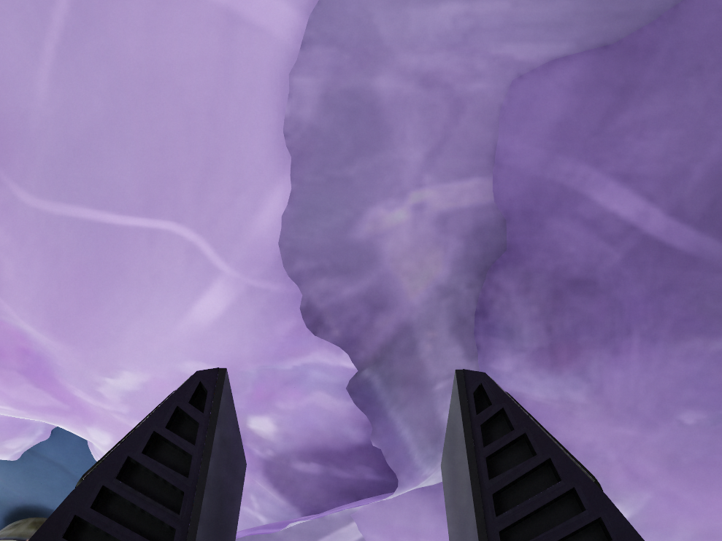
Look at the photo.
Along the viewing direction, how far away is point (676, 353), in centimetres? Digits only.

13.0

Order point (631, 147) and point (296, 364) by distance to the camera: which is closest?

point (631, 147)

Looking at this photo, what's the depth of point (68, 157), in centimetres? Digits only.

12.2

